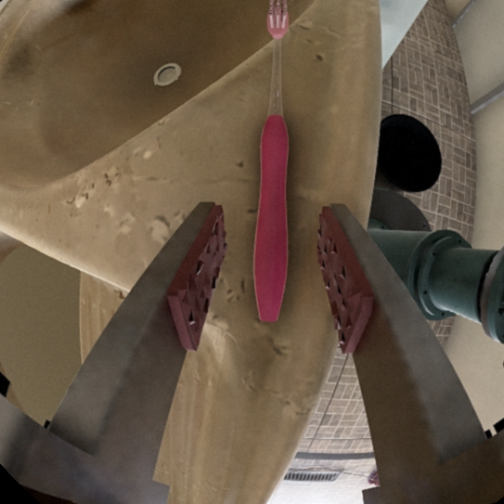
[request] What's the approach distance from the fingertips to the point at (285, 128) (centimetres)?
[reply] Around 5 centimetres.
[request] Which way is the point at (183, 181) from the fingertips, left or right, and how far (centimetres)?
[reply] Left: 4 centimetres.
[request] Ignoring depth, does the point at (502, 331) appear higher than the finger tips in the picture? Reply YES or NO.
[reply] NO.
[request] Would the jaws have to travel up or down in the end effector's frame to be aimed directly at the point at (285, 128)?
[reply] Up.
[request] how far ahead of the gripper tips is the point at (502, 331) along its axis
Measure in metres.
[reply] Around 0.04 metres.
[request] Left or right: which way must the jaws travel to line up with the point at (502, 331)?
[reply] Right.
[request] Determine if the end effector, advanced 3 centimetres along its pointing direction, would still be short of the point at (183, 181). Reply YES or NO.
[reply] YES.
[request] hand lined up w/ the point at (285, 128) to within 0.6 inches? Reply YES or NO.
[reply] NO.
